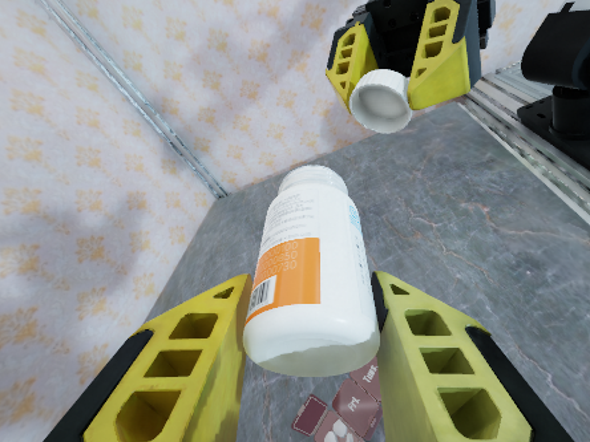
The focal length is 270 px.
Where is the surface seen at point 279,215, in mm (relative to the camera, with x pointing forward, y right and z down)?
(108, -5, -3)

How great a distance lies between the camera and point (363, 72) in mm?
180

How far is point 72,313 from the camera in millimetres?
492

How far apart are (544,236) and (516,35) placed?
50.9 cm

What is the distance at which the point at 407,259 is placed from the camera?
0.346 m

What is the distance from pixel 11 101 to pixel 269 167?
1.722ft

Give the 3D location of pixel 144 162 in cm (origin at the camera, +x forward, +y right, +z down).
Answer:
(67.7, -36.4, -15.3)

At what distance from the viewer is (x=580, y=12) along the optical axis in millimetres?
228

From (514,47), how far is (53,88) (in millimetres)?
967

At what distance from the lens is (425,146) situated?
0.479 meters

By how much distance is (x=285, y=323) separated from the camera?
0.077m

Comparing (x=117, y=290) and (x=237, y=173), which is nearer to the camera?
(x=117, y=290)

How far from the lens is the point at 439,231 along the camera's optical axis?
0.347m

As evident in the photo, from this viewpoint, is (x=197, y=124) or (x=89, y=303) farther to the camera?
(x=197, y=124)

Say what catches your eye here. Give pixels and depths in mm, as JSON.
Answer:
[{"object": "white pill bottle cap", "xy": [386, 90], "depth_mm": 161}, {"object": "dark red pill organizer", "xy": [360, 410], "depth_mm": 250}]

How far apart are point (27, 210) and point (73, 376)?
0.271 metres

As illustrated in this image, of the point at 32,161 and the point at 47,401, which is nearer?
the point at 47,401

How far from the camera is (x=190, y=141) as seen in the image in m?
0.768
